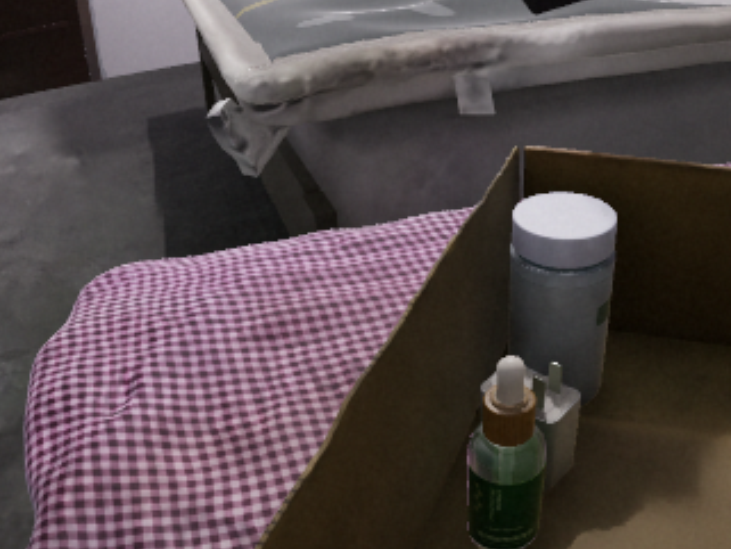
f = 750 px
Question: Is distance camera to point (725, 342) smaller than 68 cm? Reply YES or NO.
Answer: YES

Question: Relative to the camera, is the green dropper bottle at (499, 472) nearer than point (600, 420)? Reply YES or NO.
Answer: YES

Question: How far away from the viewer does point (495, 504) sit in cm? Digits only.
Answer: 28.1

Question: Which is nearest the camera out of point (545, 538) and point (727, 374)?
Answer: point (545, 538)

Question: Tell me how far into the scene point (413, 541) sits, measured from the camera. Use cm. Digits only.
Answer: 30.2

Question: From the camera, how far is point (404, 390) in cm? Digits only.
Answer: 27.4

